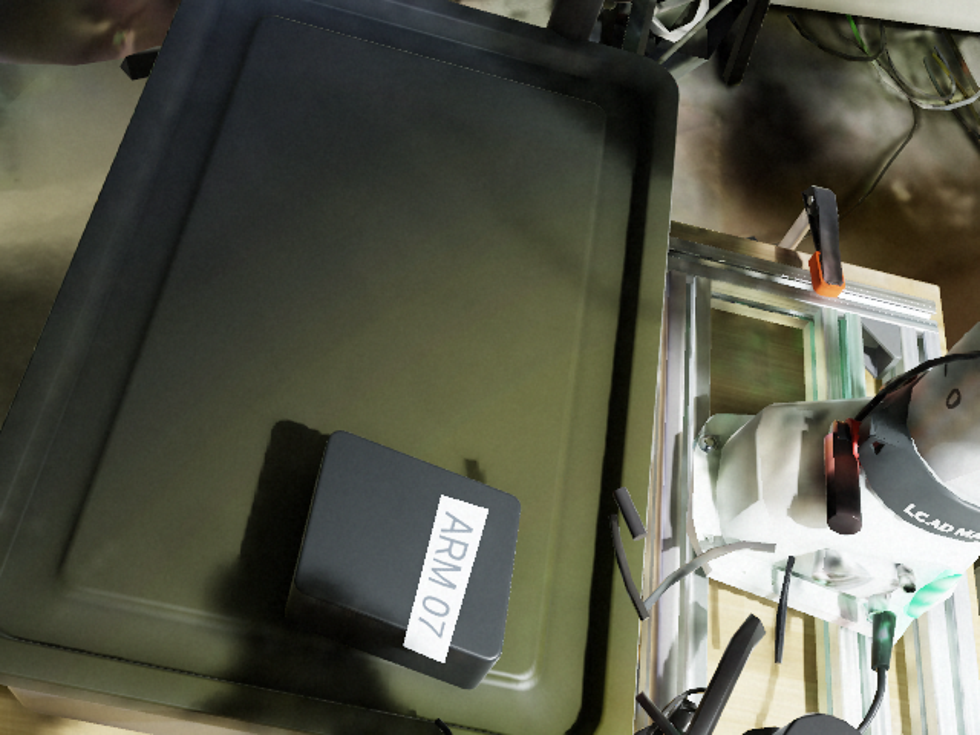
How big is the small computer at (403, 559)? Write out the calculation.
Actual size ≈ 11.8 cm
Endpoints: (306, 523), (508, 598)
Apparent size = √((508 - 306)² + (598 - 523)²) = 215 px
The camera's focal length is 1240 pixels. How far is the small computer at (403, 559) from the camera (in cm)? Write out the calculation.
Depth = focal length · actual size / apparent size = 1240 · 11.8 / 215 = 68.1 cm
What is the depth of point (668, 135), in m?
0.960
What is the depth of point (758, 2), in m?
2.246
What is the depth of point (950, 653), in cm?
93.1
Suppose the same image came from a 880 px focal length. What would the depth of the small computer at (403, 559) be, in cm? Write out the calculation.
Depth = focal length · actual size / apparent size = 880 · 11.8 / 215 = 48.3 cm
